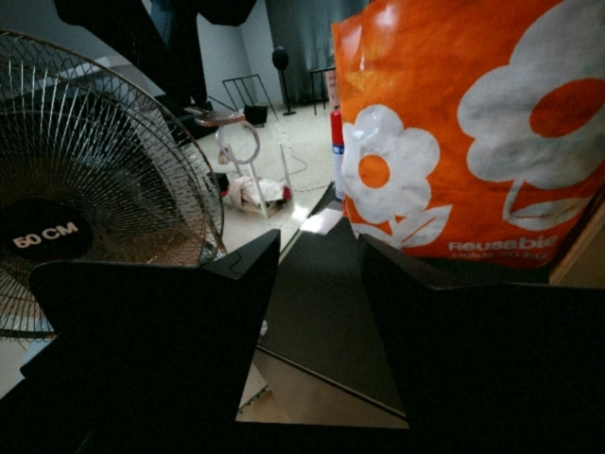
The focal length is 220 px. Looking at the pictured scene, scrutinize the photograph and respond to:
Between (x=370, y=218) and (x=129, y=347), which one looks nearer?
(x=129, y=347)

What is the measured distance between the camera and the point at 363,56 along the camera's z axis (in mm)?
280

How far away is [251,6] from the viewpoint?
18.9 centimetres

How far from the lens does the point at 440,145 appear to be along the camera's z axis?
0.862ft

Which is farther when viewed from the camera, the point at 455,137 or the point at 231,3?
the point at 455,137

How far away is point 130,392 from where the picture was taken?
0.04 metres

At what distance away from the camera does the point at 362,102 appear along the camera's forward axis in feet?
0.97

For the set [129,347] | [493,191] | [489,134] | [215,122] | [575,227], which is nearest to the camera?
[129,347]

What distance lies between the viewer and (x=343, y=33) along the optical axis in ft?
0.97

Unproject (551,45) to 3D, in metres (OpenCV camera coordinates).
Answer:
(0.205, -0.149, 0.184)

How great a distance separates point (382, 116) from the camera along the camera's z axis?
280 mm

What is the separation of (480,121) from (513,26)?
74 mm

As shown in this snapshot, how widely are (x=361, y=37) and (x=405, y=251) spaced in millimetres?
304

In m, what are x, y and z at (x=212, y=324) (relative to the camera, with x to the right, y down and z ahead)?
(-0.018, 0.019, 0.044)

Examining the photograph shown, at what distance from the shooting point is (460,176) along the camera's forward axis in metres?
0.27

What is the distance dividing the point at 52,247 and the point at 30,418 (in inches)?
17.19

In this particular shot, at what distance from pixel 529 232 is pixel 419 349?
1.067ft
